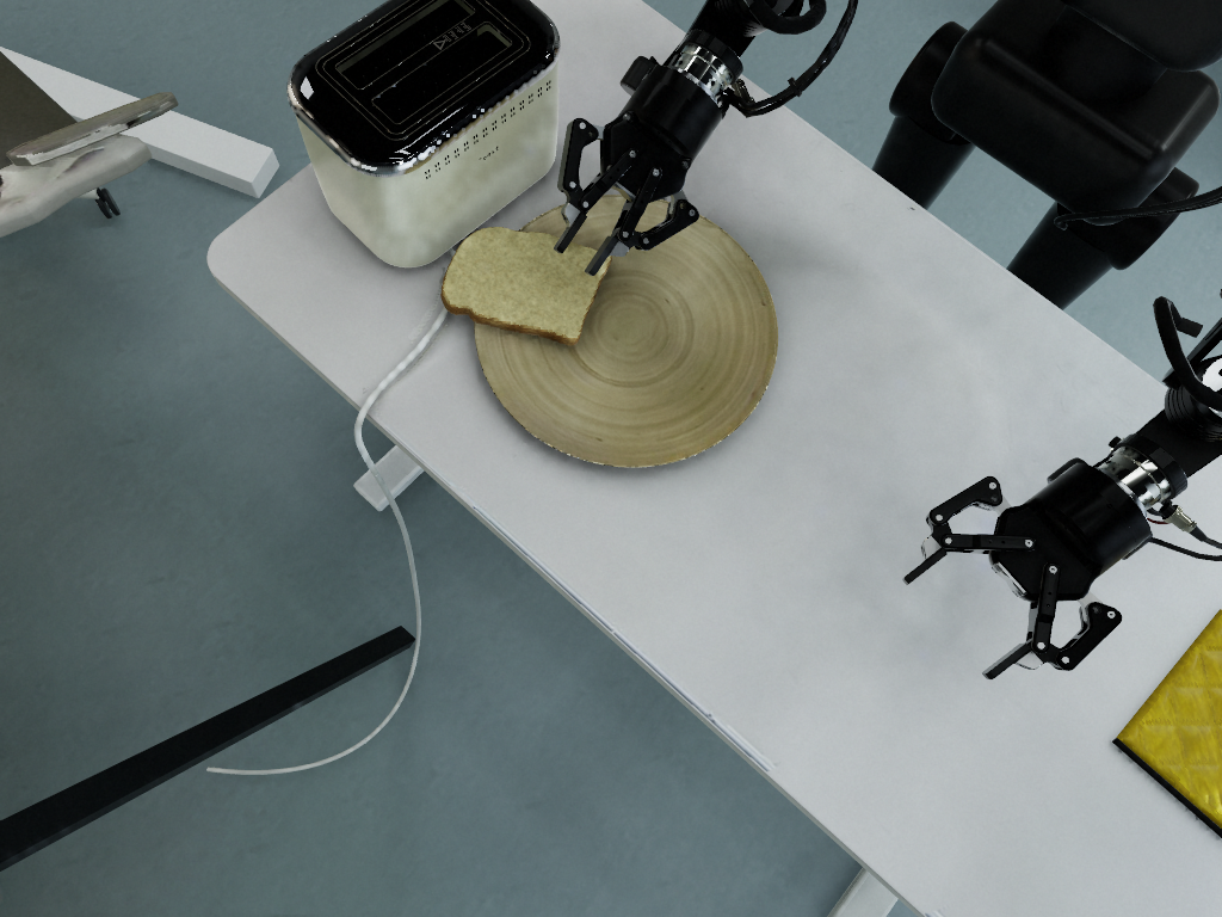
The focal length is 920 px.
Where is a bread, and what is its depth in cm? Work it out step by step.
Position in the image: (522, 302)
Endpoints: (452, 258), (591, 304)
Size in pixels = √((591 - 452)² + (304 - 258)²) = 146 px
Real size ≈ 14.4 cm
Distance from the camera = focal length × real size / size in pixels = 920 × 14.4 / 146 = 90.7 cm
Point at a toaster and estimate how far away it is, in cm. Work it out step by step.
Position in the image: (431, 155)
Endpoints: (321, 189), (558, 33)
Size in pixels = √((558 - 321)² + (189 - 33)²) = 284 px
Real size ≈ 26.8 cm
Distance from the camera = focal length × real size / size in pixels = 920 × 26.8 / 284 = 86.8 cm
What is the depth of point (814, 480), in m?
0.901
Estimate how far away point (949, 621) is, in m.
0.863
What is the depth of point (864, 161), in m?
1.940
